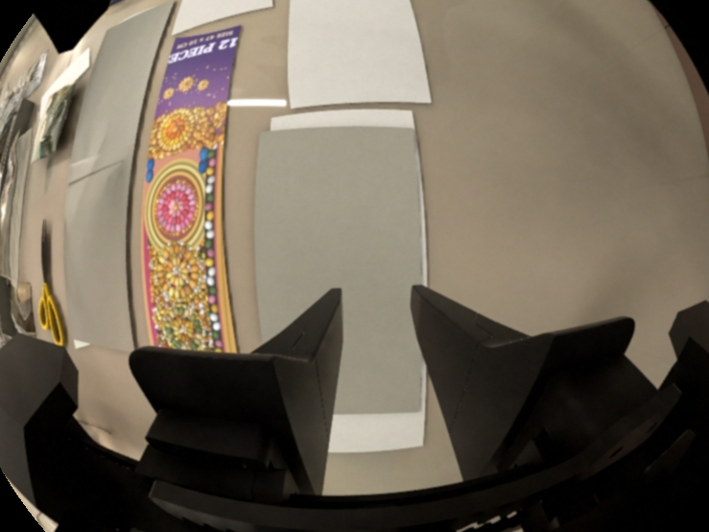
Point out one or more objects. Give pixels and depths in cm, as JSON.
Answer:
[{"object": "flat grey panel", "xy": [132, 63], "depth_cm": 20.6}, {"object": "purple orange printed card", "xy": [175, 275], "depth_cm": 22.7}]

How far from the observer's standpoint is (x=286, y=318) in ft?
0.757

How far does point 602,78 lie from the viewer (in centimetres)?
23.1

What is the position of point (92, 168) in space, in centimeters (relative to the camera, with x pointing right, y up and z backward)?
(-30.6, 11.3, -21.3)

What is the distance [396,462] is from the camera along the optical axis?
0.248 meters

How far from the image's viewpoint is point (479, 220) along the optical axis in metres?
0.236

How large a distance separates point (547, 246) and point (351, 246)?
0.653 feet

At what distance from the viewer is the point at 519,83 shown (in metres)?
0.229

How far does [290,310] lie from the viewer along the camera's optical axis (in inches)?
9.07

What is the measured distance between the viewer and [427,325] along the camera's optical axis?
89mm

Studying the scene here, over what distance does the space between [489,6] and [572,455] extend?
434 millimetres

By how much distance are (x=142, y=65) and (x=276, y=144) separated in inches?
9.08

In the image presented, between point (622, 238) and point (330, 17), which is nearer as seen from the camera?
point (330, 17)

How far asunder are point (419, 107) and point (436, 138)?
35 mm

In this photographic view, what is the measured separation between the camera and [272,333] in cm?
23.1

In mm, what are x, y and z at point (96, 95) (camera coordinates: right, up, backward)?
(-335, 221, -205)

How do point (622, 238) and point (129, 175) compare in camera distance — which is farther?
point (622, 238)
